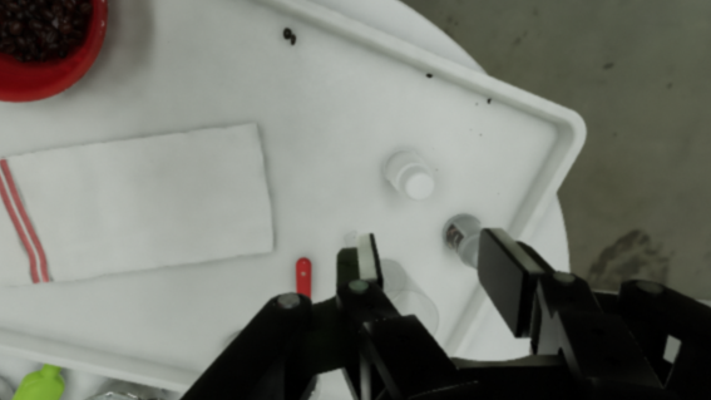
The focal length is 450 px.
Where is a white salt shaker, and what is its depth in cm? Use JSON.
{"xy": [393, 173], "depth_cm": 43.8}
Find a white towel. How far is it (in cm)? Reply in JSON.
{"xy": [213, 177], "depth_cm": 45.5}
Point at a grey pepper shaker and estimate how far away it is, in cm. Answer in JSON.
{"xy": [457, 228], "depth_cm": 48.1}
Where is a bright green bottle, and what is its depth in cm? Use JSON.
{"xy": [30, 395], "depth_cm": 50.2}
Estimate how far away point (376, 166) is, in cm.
47.1
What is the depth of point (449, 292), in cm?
53.5
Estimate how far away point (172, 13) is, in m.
0.402
